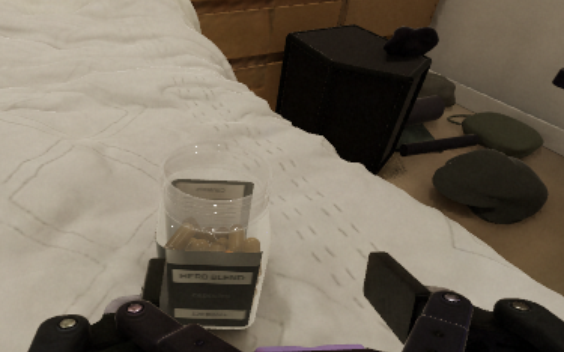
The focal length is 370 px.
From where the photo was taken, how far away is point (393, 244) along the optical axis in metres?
0.304

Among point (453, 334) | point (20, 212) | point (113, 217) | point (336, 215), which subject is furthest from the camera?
point (336, 215)

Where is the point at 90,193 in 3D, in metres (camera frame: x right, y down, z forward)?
(-0.167, 0.016, 0.296)

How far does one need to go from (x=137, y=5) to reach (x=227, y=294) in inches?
23.79

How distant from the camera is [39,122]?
361 millimetres

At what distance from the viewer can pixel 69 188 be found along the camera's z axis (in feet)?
0.939

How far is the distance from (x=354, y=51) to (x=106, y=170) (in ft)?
4.669

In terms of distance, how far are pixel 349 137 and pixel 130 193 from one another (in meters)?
1.362

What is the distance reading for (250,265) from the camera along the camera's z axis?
0.664ft

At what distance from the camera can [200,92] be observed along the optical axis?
0.485 metres

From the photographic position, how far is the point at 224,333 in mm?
238

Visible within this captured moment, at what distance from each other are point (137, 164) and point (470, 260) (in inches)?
11.32

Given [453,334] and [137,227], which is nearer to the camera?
[453,334]

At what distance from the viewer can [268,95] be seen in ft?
6.523

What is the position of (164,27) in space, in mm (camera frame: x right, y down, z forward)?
(-204, -235, 637)

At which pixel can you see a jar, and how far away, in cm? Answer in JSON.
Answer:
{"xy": [221, 245], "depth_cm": 19.1}

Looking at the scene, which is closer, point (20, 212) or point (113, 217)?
point (20, 212)

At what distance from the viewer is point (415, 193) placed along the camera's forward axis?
163.6 centimetres
